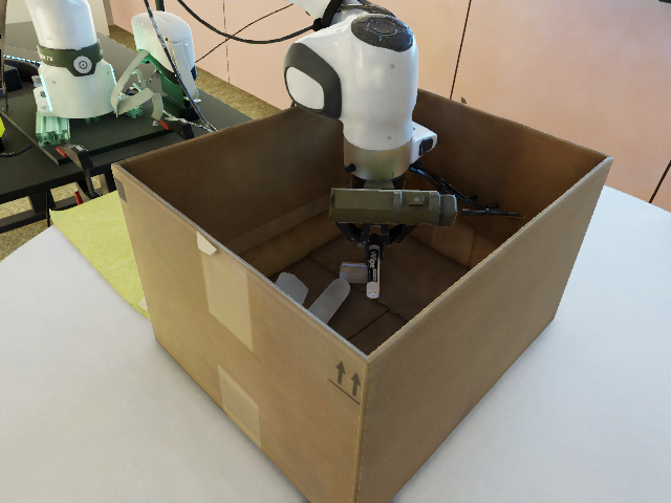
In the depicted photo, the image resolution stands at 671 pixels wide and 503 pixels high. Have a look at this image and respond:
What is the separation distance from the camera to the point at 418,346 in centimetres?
38.6

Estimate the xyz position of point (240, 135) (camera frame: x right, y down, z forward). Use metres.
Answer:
(-0.118, -0.144, 0.622)

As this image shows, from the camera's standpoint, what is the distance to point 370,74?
1.775 ft

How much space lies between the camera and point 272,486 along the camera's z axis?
1.749 ft

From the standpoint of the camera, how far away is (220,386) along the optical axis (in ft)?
1.861

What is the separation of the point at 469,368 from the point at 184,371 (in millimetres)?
357

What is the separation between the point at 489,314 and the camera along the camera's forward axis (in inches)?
19.46

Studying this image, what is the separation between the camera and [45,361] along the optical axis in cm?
64.5

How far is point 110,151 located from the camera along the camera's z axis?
1062 millimetres

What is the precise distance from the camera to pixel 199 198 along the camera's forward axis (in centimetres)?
61.5

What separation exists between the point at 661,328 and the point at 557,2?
143.1cm

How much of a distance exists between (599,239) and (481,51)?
4.426ft

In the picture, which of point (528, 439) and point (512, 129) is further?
point (512, 129)

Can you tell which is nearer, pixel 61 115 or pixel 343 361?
pixel 343 361

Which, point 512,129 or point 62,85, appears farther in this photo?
point 62,85

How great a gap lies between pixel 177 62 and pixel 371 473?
943 mm

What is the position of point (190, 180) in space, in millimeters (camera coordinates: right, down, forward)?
(-172, -84, 595)
